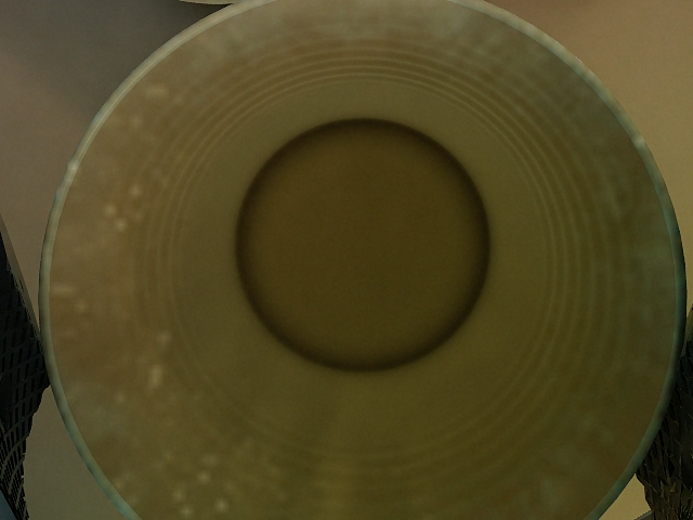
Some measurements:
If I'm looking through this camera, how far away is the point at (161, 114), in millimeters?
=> ~128 millimeters
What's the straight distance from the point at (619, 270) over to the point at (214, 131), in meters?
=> ~0.065 meters
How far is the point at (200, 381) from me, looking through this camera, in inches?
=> ~6.2 inches
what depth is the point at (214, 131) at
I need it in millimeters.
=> ~153 millimeters
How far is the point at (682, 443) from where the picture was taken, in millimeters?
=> ~118 millimeters
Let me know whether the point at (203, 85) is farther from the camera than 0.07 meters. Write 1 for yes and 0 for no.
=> 1
